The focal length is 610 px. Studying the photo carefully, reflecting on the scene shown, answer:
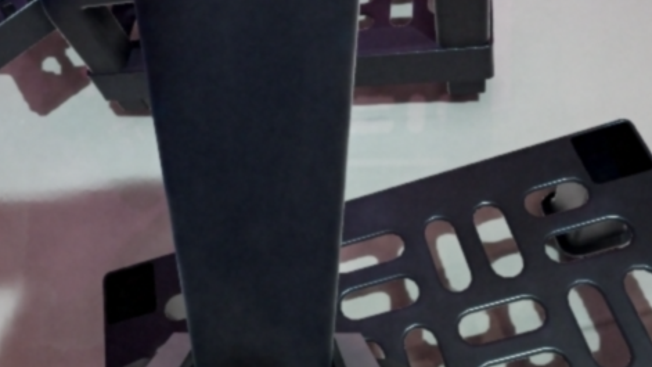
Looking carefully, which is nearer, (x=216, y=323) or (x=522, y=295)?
(x=216, y=323)

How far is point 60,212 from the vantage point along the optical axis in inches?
13.65

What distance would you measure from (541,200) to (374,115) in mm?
97

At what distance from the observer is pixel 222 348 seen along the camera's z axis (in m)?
0.09

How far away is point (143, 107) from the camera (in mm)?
357

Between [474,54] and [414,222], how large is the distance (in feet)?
0.32

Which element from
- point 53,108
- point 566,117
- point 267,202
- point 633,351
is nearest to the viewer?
point 267,202

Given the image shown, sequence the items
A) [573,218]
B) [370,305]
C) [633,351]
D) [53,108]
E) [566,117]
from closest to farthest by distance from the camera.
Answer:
[633,351], [573,218], [370,305], [566,117], [53,108]

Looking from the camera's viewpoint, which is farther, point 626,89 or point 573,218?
point 626,89

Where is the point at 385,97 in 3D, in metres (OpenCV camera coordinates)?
(0.033, -0.047, 0.339)

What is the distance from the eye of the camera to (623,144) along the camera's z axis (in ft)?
0.80

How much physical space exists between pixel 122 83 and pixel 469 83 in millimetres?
186

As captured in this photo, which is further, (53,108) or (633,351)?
(53,108)

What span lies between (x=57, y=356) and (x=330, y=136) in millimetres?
288

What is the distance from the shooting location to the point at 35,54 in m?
0.42

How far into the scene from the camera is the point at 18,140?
38.3cm

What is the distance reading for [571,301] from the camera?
10.48 inches

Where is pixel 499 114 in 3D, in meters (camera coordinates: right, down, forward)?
(0.088, -0.036, 0.319)

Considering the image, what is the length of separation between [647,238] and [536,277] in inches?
1.51

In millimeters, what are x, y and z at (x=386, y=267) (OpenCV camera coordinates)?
(22, 31, 226)

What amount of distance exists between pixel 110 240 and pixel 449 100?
0.20 metres

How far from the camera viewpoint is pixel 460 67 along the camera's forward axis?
0.29 meters

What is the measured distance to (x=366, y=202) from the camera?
0.788 feet
